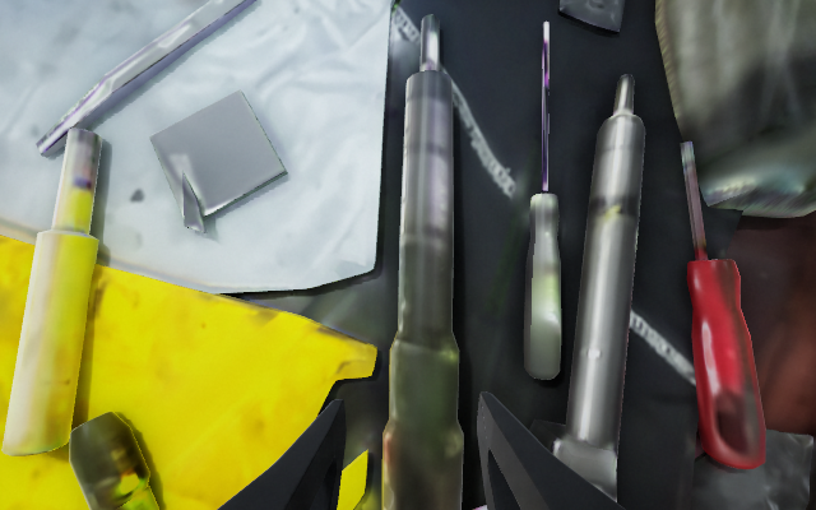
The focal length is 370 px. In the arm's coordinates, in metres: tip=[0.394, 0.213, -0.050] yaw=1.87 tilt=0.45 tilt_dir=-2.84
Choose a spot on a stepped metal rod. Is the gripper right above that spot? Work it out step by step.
Stepped metal rod: pixel (418, 389)
Where the gripper would land: (411, 395)
Error right in the picture ≈ 0.002 m
Error up in the picture ≈ 0.003 m
Picture right, in the arm's axes = (cos(yaw), sin(yaw)) = (cos(1.87), sin(1.87)) = (-0.295, 0.956)
Picture up, in the arm's axes = (-sin(yaw), cos(yaw)) = (-0.956, -0.295)
Move = error right * picture right + error up * picture up = 0.002 * (-0.295, 0.956) + 0.003 * (-0.956, -0.295) = (-0.003, 0.001) m
Goal = tip + move = (0.394, 0.213) + (-0.003, 0.001) = (0.391, 0.214) m
Length of the move = sqrt((-0.003)^2 + 0.001^2) = 0.003 m
Lined up (within 0.02 m)? 0.003 < 0.02, so yes
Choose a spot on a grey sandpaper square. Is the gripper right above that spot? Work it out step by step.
Grey sandpaper square: pixel (232, 165)
Where the gripper would land: (411, 395)
Error right in the picture ≈ -0.071 m
Error up in the picture ≈ 0.083 m
Picture right, in the arm's axes = (cos(yaw), sin(yaw)) = (cos(1.87), sin(1.87)) = (-0.295, 0.956)
Picture up, in the arm's axes = (-sin(yaw), cos(yaw)) = (-0.956, -0.295)
Move = error right * picture right + error up * picture up = -0.071 * (-0.295, 0.956) + 0.083 * (-0.956, -0.295) = (-0.058, -0.092) m
Goal = tip + move = (0.394, 0.213) + (-0.058, -0.092) = (0.336, 0.121) m
Length of the move = sqrt((-0.058)^2 + (-0.092)^2) = 0.109 m
Lined up (within 0.02 m)? 0.109 >= 0.02, so no
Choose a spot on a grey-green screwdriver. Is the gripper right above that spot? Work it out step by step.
Grey-green screwdriver: pixel (541, 265)
Where the gripper would land: (411, 395)
Error right in the picture ≈ 0.048 m
Error up in the picture ≈ 0.045 m
Picture right, in the arm's axes = (cos(yaw), sin(yaw)) = (cos(1.87), sin(1.87)) = (-0.295, 0.956)
Picture up, in the arm's axes = (-sin(yaw), cos(yaw)) = (-0.956, -0.295)
Move = error right * picture right + error up * picture up = 0.048 * (-0.295, 0.956) + 0.045 * (-0.956, -0.295) = (-0.057, 0.033) m
Goal = tip + move = (0.394, 0.213) + (-0.057, 0.033) = (0.337, 0.246) m
Length of the move = sqrt((-0.057)^2 + 0.033^2) = 0.066 m
Lined up (within 0.02 m)? 0.066 >= 0.02, so no
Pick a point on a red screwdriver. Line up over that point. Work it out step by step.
Red screwdriver: pixel (717, 335)
Where the gripper would land: (411, 395)
Error right in the picture ≈ 0.113 m
Error up in the picture ≈ 0.018 m
Picture right, in the arm's axes = (cos(yaw), sin(yaw)) = (cos(1.87), sin(1.87)) = (-0.295, 0.956)
Picture up, in the arm's axes = (-sin(yaw), cos(yaw)) = (-0.956, -0.295)
Move = error right * picture right + error up * picture up = 0.113 * (-0.295, 0.956) + 0.018 * (-0.956, -0.295) = (-0.051, 0.103) m
Goal = tip + move = (0.394, 0.213) + (-0.051, 0.103) = (0.343, 0.316) m
Length of the move = sqrt((-0.051)^2 + 0.103^2) = 0.115 m
Lined up before moving (within 0.02 m)? 0.115 >= 0.02, so no
